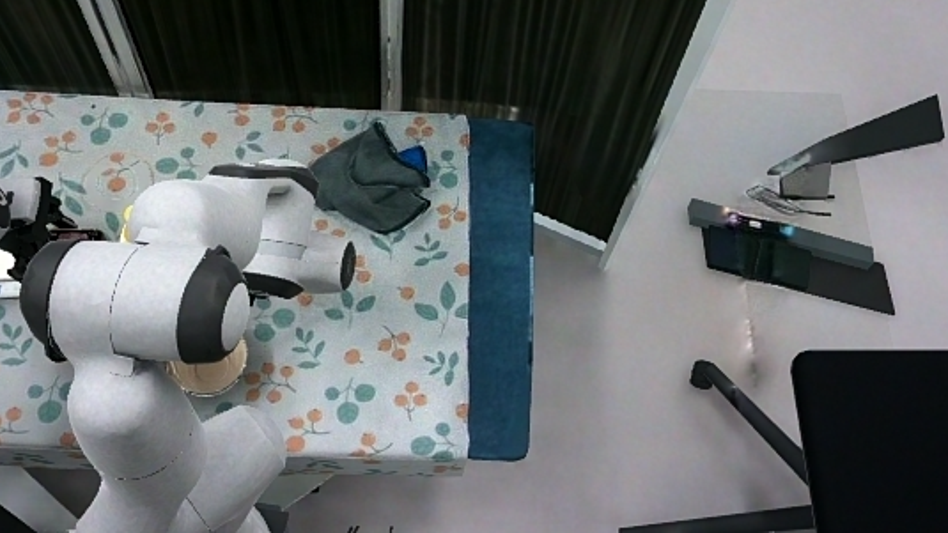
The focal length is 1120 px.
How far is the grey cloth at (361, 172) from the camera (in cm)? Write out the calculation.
True span ≈ 20.1 cm
Opposite edges: (326, 152), (426, 209)
Span in pixels = √((426 - 326)² + (209 - 152)²) = 115 px
Depth = focal length · true span / span in pixels = 1120 · 20.1 / 115 = 195.8 cm
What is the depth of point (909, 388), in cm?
210.0
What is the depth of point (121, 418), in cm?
106.2
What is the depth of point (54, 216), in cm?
170.0
